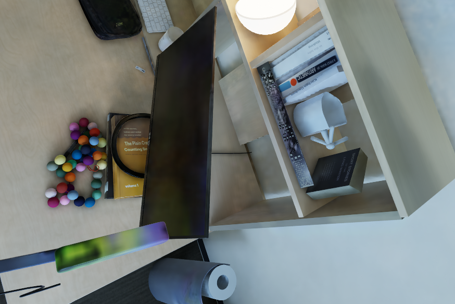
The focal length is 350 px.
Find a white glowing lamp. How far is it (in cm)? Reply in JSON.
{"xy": [262, 10], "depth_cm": 81.5}
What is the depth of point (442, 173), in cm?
71.4
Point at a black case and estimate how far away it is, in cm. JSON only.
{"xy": [111, 22], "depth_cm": 115.7}
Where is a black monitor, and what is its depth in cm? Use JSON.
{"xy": [178, 179], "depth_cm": 80.3}
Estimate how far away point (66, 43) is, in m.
1.097
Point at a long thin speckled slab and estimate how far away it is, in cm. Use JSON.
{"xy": [278, 113], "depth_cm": 84.6}
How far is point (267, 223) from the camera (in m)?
0.923
